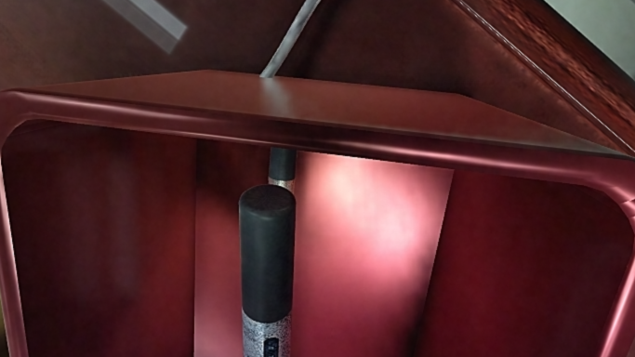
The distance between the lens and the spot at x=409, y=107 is 73 mm.
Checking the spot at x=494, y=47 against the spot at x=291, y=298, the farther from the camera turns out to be the spot at x=494, y=47.
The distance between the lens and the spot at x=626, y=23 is 722 mm.
